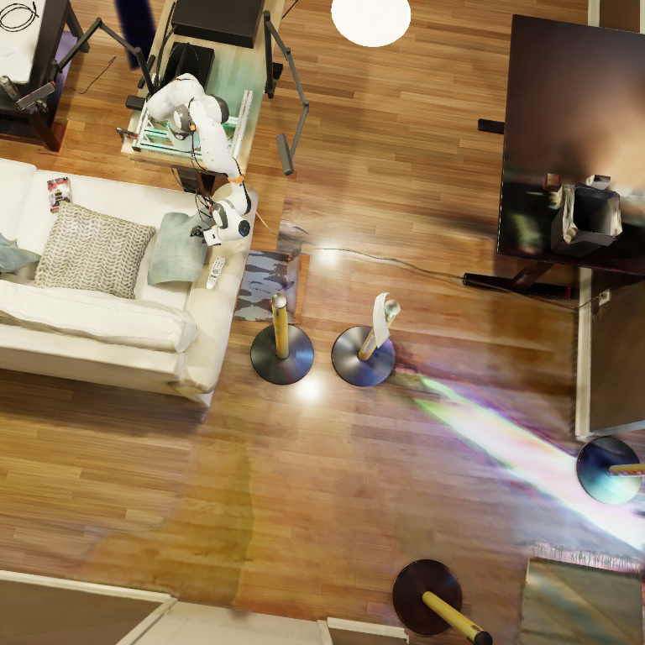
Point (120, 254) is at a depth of 10 ft.
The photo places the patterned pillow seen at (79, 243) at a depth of 10 ft.
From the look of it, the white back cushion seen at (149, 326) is 9 ft from the camera.
